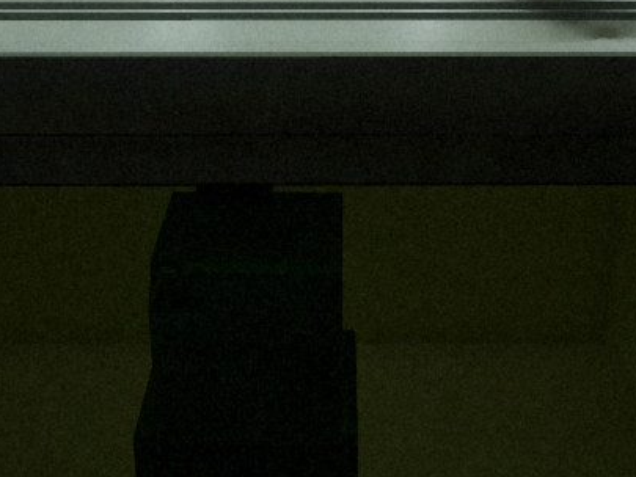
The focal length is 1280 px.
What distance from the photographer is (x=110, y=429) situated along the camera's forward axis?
0.44 meters

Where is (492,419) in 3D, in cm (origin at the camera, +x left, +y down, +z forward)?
(-6.0, 6.3, 44.3)

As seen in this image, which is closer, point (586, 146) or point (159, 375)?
point (586, 146)

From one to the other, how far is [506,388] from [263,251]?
6.71 inches

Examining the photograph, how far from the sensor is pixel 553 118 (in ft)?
0.90

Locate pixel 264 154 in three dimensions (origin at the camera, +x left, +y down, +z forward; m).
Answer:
(0.012, -0.018, 0.281)

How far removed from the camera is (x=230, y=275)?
1.022 feet

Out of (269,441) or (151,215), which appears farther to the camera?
(151,215)

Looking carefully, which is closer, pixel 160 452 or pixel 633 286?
pixel 160 452

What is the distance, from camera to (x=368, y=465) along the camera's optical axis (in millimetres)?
418

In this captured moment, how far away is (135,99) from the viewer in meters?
0.28

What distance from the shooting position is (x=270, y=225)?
33.8cm

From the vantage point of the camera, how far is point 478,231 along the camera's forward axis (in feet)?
1.56

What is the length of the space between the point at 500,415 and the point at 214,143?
204mm

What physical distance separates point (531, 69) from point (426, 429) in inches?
7.66

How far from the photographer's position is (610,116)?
27.5 centimetres

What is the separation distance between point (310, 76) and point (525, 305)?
237 mm
